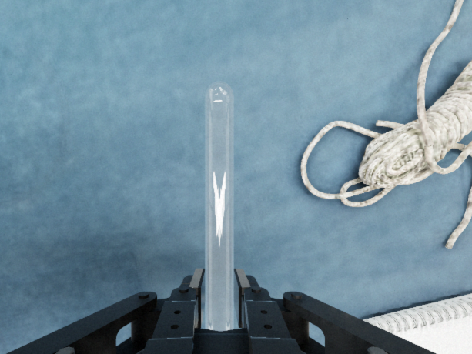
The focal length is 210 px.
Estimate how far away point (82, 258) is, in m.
0.23
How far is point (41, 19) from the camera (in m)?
0.20
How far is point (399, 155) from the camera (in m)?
0.18
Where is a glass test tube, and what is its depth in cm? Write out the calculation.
Pixel: (220, 119)
Endpoints: (205, 205), (234, 205)
Size in the image = 234 − 205 = 29 px
Actual size ≈ 1.9 cm
Depth = focal length × actual size ÷ size in the image = 210 × 1.9 ÷ 29 = 13.8 cm
